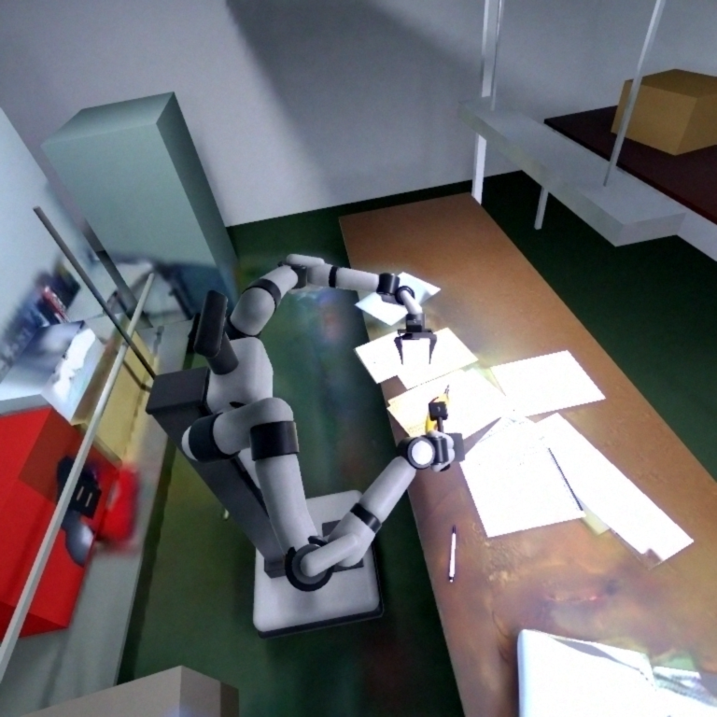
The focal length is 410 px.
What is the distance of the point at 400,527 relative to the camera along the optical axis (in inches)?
73.59

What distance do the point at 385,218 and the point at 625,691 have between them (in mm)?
2018

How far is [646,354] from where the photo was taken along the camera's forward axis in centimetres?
239.8

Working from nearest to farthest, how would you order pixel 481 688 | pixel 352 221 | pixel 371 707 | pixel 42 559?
pixel 481 688 → pixel 42 559 → pixel 371 707 → pixel 352 221

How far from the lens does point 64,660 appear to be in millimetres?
1499

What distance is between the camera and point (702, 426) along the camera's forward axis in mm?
2036

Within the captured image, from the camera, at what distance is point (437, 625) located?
1.590m

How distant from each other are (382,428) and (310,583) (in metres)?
1.578

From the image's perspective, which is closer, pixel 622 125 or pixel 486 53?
pixel 622 125

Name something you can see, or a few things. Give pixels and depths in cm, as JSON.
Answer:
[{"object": "cream form sheet", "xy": [426, 373], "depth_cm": 139.2}, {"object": "white printed sheet", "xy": [498, 485], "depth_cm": 108.3}]

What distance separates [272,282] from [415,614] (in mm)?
1407

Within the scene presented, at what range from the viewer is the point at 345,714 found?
4.718 feet

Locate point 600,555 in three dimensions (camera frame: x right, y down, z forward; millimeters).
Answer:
(552, 448, 942)

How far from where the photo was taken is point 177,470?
2239 mm

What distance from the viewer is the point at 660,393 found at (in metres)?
2.199

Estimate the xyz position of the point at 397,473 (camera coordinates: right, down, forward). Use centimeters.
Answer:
(7.4, 22.1, 79.3)

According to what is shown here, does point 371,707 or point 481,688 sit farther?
point 371,707

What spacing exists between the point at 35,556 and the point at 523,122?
6.959ft
